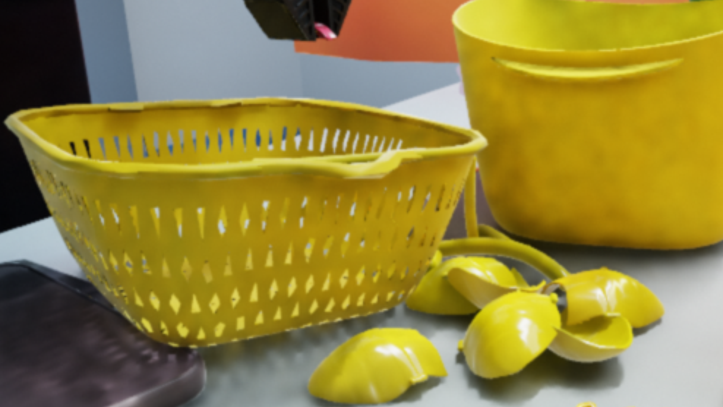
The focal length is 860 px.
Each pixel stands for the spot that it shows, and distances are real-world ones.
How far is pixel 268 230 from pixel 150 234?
0.037 meters

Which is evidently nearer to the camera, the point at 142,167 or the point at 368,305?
the point at 142,167

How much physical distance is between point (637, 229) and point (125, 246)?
22.9 centimetres

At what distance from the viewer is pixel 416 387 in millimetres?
292

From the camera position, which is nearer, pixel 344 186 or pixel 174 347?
pixel 344 186

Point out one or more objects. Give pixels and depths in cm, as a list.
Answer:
- yellow plastic shell (583, 293): 31.8 cm
- yellow tub (647, 157): 36.7 cm
- yellow mesh basket (226, 189): 26.6 cm

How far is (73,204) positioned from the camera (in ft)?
0.947

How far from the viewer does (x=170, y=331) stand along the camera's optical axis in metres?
0.293

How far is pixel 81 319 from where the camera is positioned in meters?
0.338

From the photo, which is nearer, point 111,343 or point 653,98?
point 111,343

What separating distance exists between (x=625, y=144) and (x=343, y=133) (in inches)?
5.47

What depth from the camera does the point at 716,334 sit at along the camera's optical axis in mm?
314

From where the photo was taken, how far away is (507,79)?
38.1 cm

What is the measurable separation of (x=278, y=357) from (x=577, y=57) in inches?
6.87

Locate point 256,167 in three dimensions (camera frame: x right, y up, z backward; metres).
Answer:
(-0.032, 0.011, -0.264)

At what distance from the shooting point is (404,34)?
103.5 centimetres

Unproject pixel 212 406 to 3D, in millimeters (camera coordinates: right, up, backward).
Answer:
(-50, -68, -289)

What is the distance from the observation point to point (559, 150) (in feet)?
1.251
